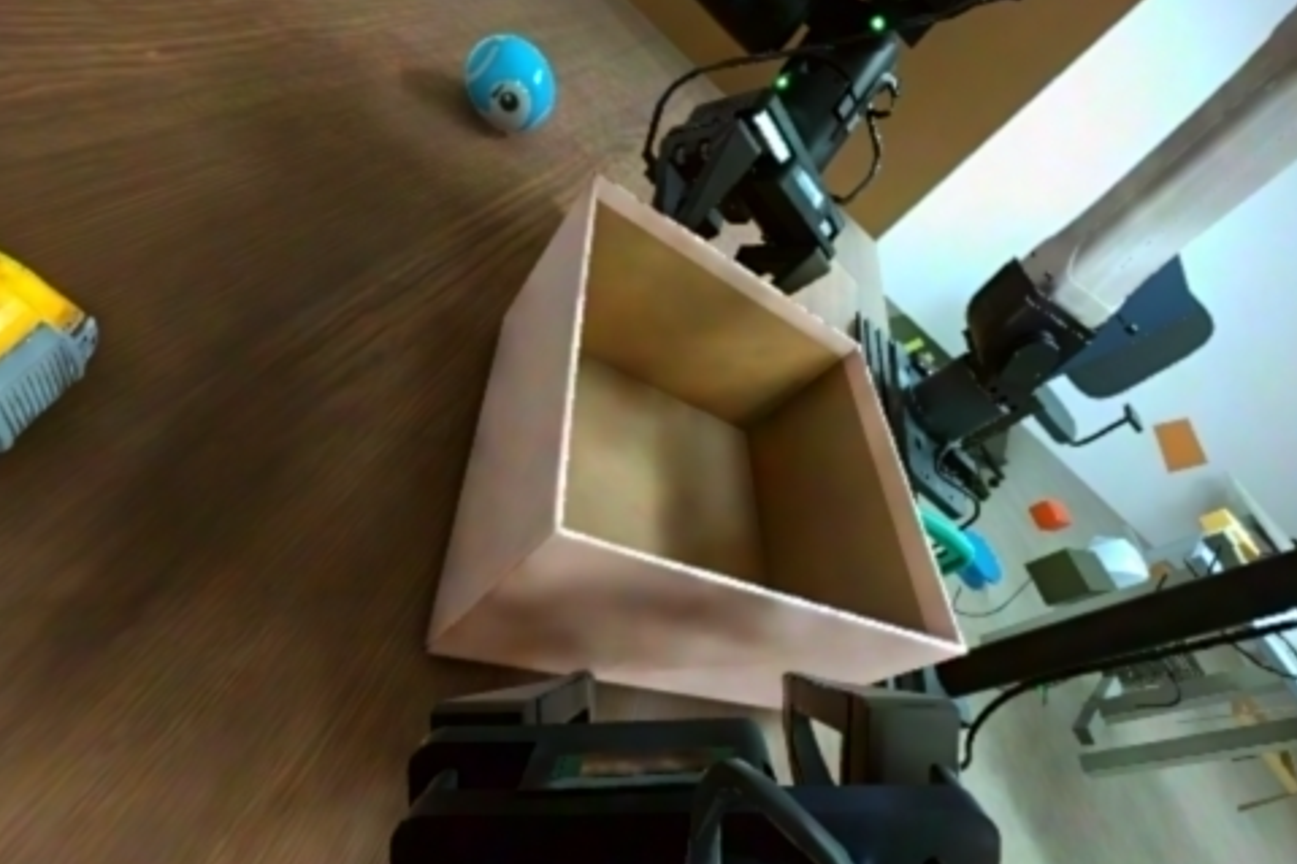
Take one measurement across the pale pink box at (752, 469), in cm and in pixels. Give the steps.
Real size ≈ 20.6 cm
Opposite edges: (482, 404), (917, 510)
Size in pixels = √((917 - 482)² + (510 - 404)²) = 448 px
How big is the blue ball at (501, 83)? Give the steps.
Real size ≈ 5.7 cm
Opposite edges: (465, 83), (551, 83)
Size in pixels = 551 - 465 = 86 px
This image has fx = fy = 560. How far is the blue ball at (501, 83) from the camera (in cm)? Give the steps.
Distance from the camera = focal length · real size / size in pixels = 560 · 5.7 / 86 = 37.1 cm
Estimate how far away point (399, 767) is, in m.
0.18
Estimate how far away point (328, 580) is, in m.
0.19
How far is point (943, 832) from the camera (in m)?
0.09
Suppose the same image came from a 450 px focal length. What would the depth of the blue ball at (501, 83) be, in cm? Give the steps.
Distance from the camera = focal length · real size / size in pixels = 450 · 5.7 / 86 = 29.8 cm
